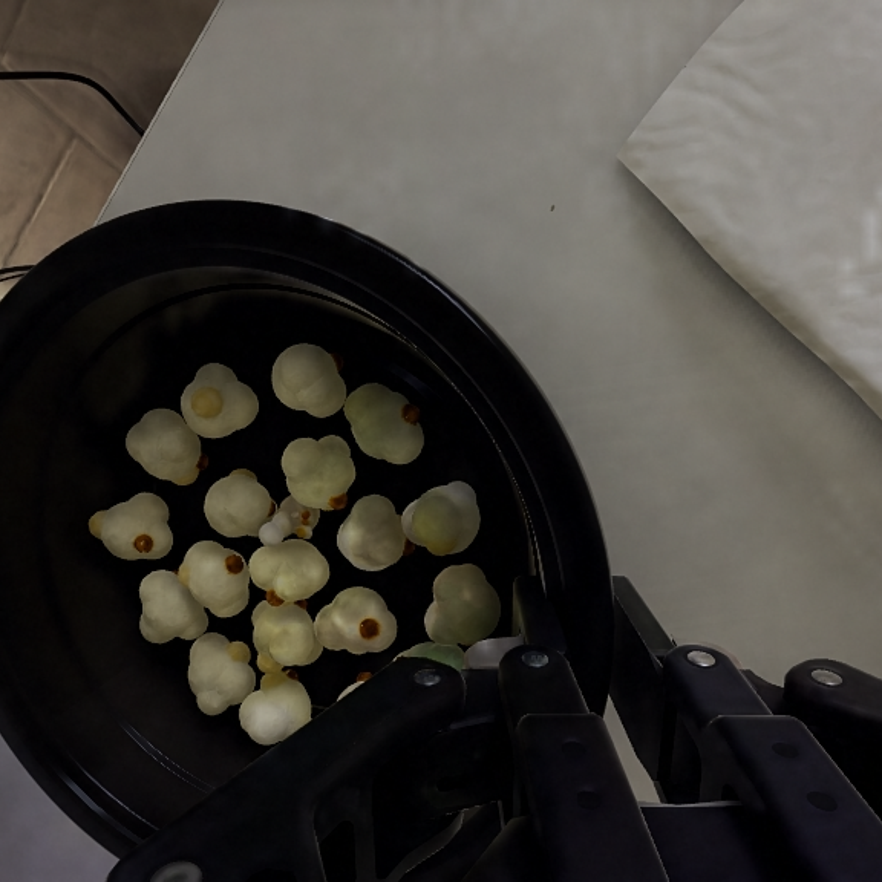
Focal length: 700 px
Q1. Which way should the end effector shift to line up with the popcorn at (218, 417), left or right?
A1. left

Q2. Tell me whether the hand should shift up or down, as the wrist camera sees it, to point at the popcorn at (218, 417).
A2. up

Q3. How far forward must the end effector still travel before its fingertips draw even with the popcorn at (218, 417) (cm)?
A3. 4.1 centimetres

